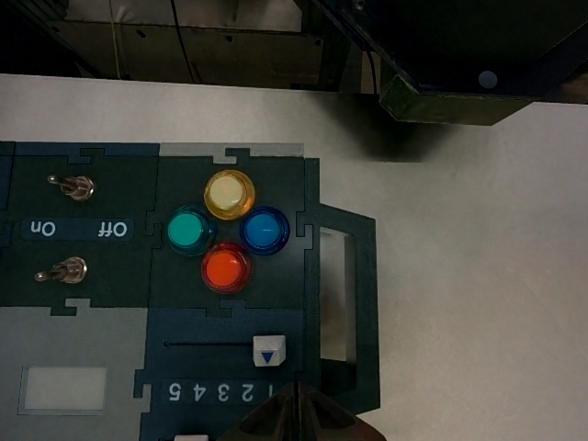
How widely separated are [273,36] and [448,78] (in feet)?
1.020

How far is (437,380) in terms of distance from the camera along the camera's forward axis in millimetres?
209

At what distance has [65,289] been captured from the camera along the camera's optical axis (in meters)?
0.135

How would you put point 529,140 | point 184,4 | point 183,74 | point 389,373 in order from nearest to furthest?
point 389,373 < point 529,140 < point 184,4 < point 183,74

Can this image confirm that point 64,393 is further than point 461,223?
No

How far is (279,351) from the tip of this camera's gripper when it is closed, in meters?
0.024

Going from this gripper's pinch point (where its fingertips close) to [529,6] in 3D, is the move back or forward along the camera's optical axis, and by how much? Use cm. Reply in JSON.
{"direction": "back", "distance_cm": 2.2}

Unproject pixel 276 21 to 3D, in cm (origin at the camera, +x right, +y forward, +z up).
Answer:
(-2.7, 31.6, 30.0)

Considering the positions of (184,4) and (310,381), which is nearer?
(310,381)

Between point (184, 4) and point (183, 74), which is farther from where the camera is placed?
point (183, 74)

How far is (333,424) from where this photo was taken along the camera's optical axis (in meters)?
0.080

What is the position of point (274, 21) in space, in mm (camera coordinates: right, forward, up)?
(-30, 316, 300)

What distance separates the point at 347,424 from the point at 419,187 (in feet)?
0.719

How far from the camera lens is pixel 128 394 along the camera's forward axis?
0.425 ft

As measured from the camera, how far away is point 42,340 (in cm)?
13.3

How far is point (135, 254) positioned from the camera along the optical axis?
0.450ft

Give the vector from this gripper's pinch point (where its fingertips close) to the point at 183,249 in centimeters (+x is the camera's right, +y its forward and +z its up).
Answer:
(-7.2, 2.0, 7.7)

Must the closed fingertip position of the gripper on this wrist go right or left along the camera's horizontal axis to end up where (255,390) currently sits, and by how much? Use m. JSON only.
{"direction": "left", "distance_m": 0.025}

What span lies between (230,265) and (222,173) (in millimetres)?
60

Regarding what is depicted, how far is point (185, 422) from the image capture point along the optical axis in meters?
0.128

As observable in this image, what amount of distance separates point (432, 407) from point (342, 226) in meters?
0.220

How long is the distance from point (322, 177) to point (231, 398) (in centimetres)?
19.8

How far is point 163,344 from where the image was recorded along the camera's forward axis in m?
0.132

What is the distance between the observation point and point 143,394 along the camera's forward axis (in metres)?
0.129

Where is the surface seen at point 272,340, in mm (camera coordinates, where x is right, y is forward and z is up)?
(-13, 125, -71)

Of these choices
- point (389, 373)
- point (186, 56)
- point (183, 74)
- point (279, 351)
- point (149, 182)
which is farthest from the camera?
point (183, 74)

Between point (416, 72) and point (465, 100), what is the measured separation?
0.035m
